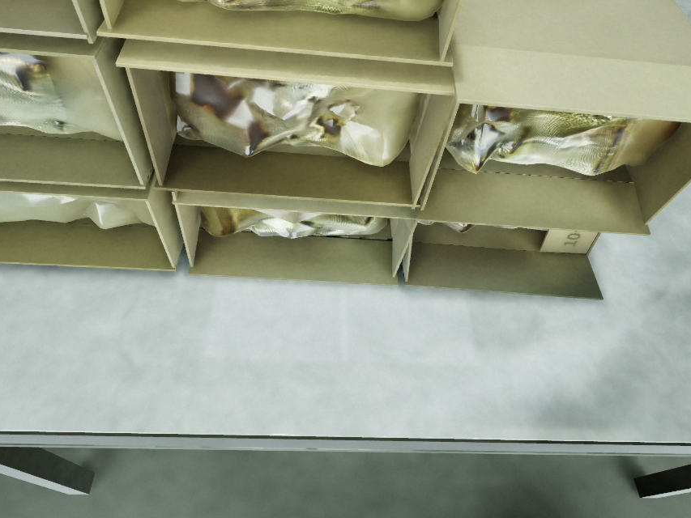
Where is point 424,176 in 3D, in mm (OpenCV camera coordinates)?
(49, -51, 280)

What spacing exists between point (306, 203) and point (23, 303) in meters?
0.235

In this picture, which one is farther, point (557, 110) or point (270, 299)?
point (270, 299)

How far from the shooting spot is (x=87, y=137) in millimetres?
313

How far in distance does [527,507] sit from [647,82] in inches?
39.21

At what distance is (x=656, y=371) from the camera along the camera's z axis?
0.366 m

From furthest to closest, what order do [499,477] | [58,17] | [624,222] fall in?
[499,477], [624,222], [58,17]

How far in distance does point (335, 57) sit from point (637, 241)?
0.371 m

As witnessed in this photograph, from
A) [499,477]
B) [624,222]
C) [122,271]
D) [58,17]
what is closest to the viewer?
[58,17]

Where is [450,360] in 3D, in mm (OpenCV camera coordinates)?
(83, 80, 353)

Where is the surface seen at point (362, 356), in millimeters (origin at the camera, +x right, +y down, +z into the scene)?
(13, 76, 348)

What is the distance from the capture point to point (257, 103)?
276 millimetres

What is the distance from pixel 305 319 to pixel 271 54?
0.660 feet

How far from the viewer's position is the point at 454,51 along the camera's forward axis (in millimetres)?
246

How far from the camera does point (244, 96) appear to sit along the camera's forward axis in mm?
276

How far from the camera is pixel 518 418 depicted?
0.333 meters

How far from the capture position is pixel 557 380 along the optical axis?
35.3 cm

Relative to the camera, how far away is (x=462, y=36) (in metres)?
0.257

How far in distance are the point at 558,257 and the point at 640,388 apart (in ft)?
0.415

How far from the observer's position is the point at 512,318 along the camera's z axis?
38.1 centimetres

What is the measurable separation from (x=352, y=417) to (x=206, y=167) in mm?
202

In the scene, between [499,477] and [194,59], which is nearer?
[194,59]

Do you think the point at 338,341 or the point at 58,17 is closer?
the point at 58,17
